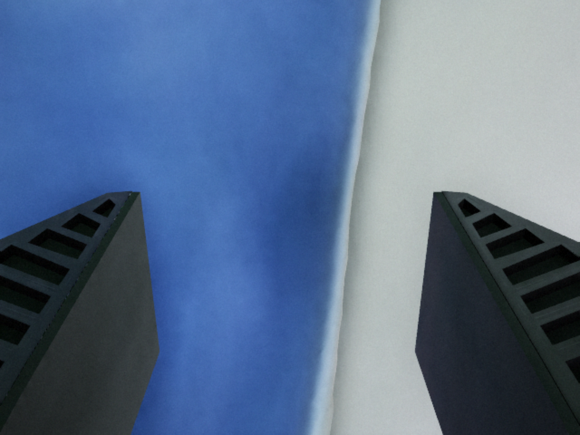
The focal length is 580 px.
Figure out the three-component gripper-frame offset to the surface at (239,335). A rough figure will do. It's 0in to the left, 1in down and 1in forward.
In the hand cam, gripper up or down to aim squarely at the surface at (41,72)? Up, as the camera sees it.
Would the surface at (149,94) remain out ahead of the end effector after it moves 0.6in forward? Yes or no? Yes.
Gripper needs to go left or right to reach the surface at (41,72)? Going by the photo, left.
left or right to line up w/ the surface at (149,94)? The surface at (149,94)? left.
